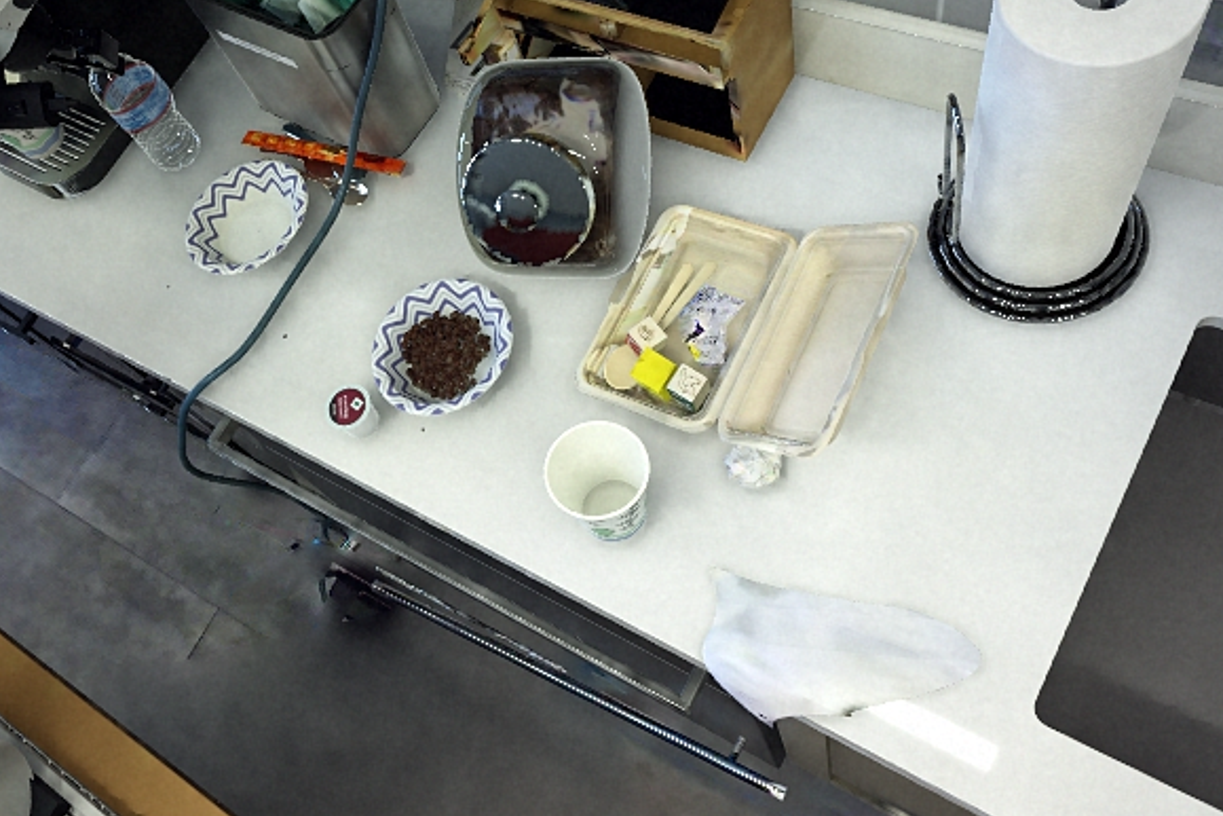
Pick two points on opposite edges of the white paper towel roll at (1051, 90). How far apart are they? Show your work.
Real size ≈ 13.4 cm
Endpoints: (984, 63), (1158, 133)
Size in the image = sqrt((1158 - 984)^2 + (133 - 63)^2) = 188 px
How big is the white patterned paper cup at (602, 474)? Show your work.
Real size ≈ 10.4 cm
Endpoints: (559, 437), (646, 512)
Size in the image = sqrt((646 - 559)^2 + (512 - 437)^2) = 115 px
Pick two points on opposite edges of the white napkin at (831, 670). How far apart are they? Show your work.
Real size ≈ 9.8 cm
Endpoints: (822, 716), (847, 600)
Size in the image = sqrt((847 - 822)^2 + (716 - 600)^2) = 119 px
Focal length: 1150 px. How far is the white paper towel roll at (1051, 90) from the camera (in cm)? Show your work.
Distance from the camera = focal length * real size / size in the image = 1150 * 13.4 / 188 = 82.0 cm
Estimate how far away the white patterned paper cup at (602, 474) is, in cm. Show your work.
Distance from the camera = focal length * real size / size in the image = 1150 * 10.4 / 115 = 104.0 cm
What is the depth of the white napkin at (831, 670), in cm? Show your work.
Distance from the camera = focal length * real size / size in the image = 1150 * 9.8 / 119 = 94.7 cm
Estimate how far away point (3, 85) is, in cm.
109.8
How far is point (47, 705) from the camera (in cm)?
128.7
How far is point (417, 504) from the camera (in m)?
1.13
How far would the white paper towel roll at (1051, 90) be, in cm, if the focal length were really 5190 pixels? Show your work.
Distance from the camera = focal length * real size / size in the image = 5190 * 13.4 / 188 = 369.9 cm
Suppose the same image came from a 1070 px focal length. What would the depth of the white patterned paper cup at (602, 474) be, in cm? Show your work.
Distance from the camera = focal length * real size / size in the image = 1070 * 10.4 / 115 = 96.8 cm
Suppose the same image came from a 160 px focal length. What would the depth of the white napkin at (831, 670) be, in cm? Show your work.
Distance from the camera = focal length * real size / size in the image = 160 * 9.8 / 119 = 13.2 cm
